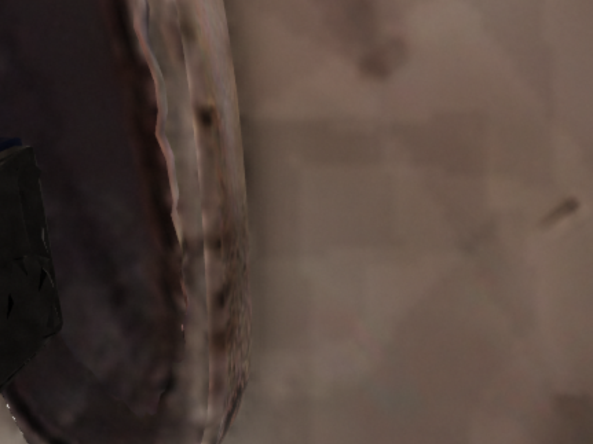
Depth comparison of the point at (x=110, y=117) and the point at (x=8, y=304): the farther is the point at (x=110, y=117).
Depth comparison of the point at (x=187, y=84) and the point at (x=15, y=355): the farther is the point at (x=187, y=84).
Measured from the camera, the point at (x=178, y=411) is 129 mm away.
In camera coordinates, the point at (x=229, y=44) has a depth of 138 mm.
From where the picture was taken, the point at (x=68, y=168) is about 122 mm away.
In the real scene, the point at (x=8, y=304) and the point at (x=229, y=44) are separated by 72 mm, point to point.
